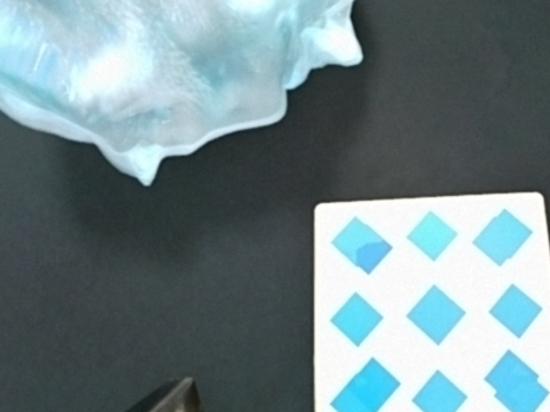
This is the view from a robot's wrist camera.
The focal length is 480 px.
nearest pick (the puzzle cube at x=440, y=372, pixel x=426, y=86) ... The puzzle cube at x=440, y=372
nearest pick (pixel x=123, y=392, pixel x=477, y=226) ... Pixel x=477, y=226
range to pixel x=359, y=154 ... 17.7 cm
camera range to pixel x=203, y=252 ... 18.3 cm
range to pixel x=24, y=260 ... 20.0 cm
